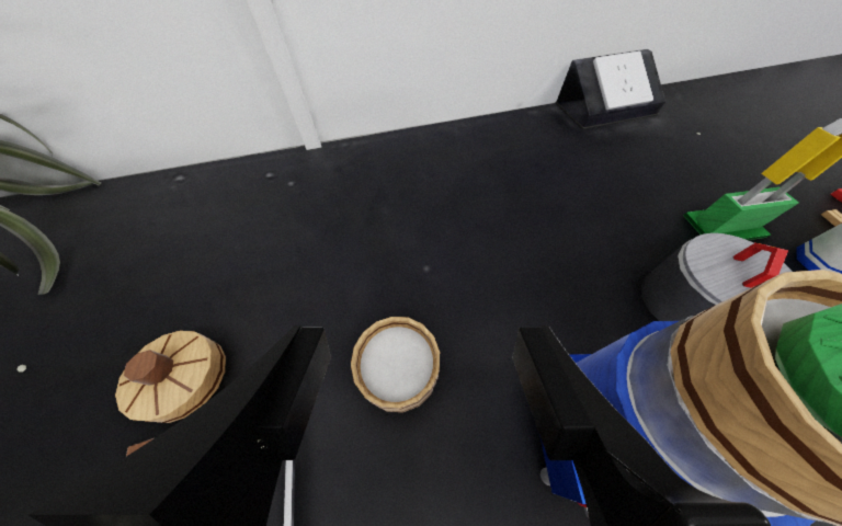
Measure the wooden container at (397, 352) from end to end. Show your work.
True span ≈ 7.2 cm
Opposite edges: (350, 364), (439, 364)
Apparent span = 439 - 350 = 89 px
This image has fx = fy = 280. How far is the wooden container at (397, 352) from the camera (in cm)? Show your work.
Depth = focal length * true span / apparent span = 280 * 7.2 / 89 = 22.7 cm
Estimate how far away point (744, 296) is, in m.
0.097
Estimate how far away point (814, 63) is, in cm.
59.6
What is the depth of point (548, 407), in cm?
9.3
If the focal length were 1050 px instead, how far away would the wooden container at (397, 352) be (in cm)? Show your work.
Depth = focal length * true span / apparent span = 1050 * 7.2 / 89 = 84.9 cm
